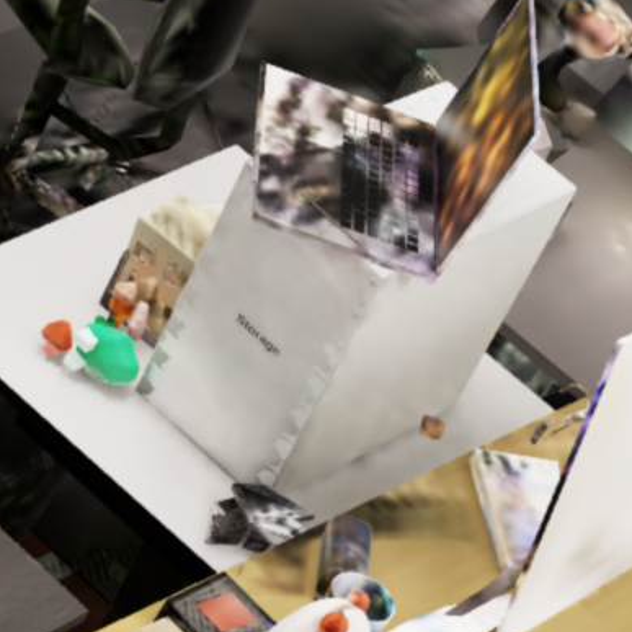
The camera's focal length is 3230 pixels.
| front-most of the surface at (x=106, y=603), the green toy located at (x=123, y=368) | the green toy located at (x=123, y=368) |
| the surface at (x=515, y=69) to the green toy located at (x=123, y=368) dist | 2.2 ft |
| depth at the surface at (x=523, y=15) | 14.1 ft |
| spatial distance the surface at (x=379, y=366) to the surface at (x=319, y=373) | 0.4 ft |
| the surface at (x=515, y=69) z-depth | 13.9 ft |
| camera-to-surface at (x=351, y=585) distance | 13.0 ft |
